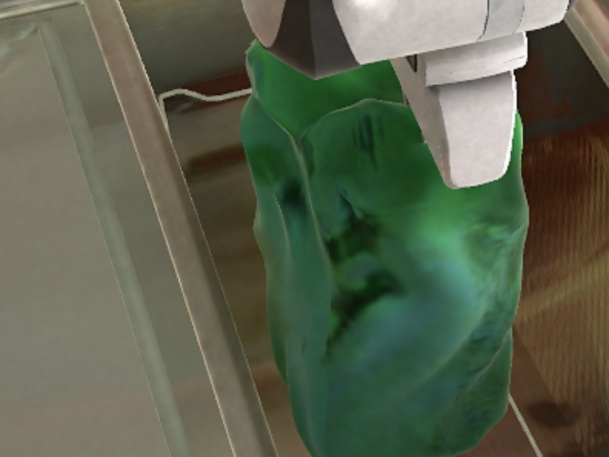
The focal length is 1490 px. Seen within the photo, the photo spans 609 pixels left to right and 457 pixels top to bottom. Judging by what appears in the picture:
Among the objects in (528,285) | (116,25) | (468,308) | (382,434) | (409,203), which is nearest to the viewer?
(409,203)

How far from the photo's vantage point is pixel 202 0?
1.371m

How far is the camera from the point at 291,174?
102.4 cm

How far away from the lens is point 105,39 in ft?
4.187

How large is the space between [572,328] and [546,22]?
806 mm

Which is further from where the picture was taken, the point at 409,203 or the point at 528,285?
the point at 528,285

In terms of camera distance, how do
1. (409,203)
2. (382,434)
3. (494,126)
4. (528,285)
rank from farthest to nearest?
(528,285)
(382,434)
(409,203)
(494,126)

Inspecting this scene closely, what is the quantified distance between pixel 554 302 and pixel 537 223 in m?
0.085

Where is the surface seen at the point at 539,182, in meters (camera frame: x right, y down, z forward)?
(0.240, -0.047, 1.518)

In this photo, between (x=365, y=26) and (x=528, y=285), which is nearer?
(x=365, y=26)

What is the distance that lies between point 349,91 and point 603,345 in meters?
0.559

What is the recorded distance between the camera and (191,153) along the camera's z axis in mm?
1482

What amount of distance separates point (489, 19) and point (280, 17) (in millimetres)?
106

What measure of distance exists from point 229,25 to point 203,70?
0.054 meters

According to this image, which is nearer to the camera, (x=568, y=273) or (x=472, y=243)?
(x=472, y=243)

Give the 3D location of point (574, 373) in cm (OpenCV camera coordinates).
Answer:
(28.3, 15.2, 155.6)

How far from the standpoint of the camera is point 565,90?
139.0cm

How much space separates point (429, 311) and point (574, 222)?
47.9 centimetres

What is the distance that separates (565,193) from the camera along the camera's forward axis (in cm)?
145.5

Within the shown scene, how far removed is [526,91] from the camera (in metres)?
1.489

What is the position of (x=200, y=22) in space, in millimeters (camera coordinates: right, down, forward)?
(-95, -189, 1371)

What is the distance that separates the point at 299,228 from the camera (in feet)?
3.360

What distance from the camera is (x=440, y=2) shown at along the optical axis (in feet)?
2.386
